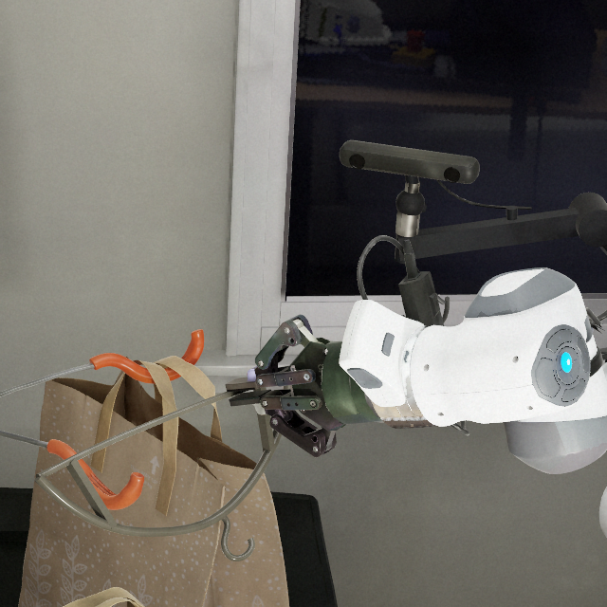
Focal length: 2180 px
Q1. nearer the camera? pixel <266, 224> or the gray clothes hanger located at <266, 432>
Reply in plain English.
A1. Between pixel <266, 224> and the gray clothes hanger located at <266, 432>, the lens is nearest to the gray clothes hanger located at <266, 432>.

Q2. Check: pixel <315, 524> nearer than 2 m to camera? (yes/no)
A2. No

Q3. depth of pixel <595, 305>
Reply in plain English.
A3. Along the camera's viewing axis, pixel <595, 305> is 3.82 m out.

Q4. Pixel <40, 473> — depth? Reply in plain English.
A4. From where the picture was taken, pixel <40, 473> is about 1.86 m away.

